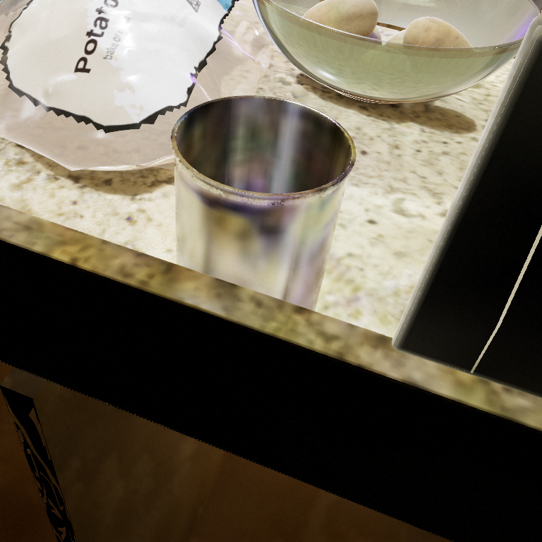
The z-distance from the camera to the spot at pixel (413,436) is 24 cm.
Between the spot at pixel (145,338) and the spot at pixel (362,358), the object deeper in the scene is the spot at pixel (145,338).
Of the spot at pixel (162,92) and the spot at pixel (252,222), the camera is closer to the spot at pixel (252,222).
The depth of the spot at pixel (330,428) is 26 cm.
